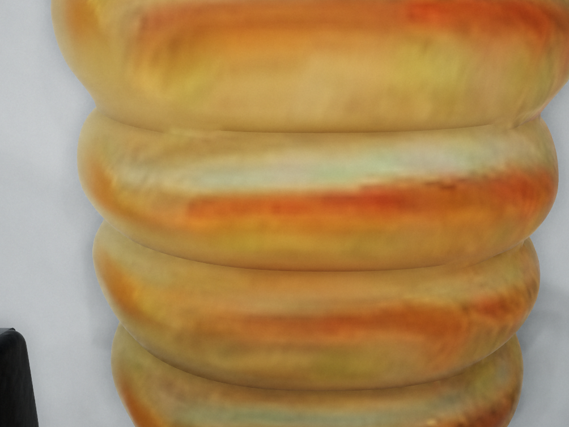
> Say the depth of the point at (210, 115). In centimetres, please. Digits only.
8
> What's the depth of the point at (448, 326) in this frame? In centimetres, please. Digits only.
8
> Estimate the camera's range to the point at (472, 380). In centimetres, please. Digits only.
9
> Roughly how far is the point at (274, 383) from the point at (448, 326) in the actual scene? In centimetres, please. Digits only.
2
> Judging from the image, how far is the point at (192, 192) from the point at (472, 380)? In centimetres, please. Digits only.
5
> How far away from the viewer does the point at (341, 388) sit? In centimetres, please. Digits only.
9
> What's the depth of the point at (192, 192) in this frame? In centimetres, please. Digits only.
8
